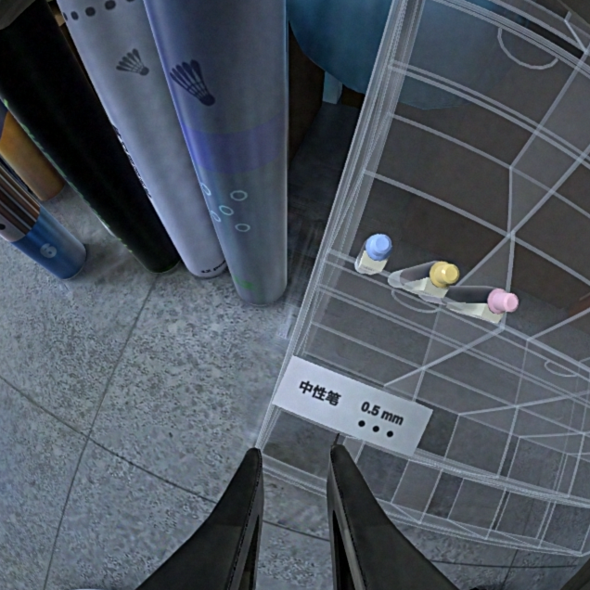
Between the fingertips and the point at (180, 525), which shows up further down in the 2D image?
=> The point at (180, 525)
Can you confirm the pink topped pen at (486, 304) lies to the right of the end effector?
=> Yes
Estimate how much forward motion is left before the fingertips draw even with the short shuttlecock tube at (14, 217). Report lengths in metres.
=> 0.239 m
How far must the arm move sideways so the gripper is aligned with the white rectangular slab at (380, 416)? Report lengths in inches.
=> Right 1.7 in
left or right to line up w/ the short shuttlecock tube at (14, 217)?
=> Left
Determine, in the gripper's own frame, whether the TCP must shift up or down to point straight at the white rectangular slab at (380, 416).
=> Down
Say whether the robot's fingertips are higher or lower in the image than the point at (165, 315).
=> Lower
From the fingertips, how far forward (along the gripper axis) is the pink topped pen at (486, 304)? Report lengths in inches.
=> 1.3 in
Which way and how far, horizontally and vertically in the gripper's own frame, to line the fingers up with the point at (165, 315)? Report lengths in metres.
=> Left 0.168 m and down 0.124 m
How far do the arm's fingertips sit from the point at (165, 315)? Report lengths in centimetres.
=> 37.1 cm
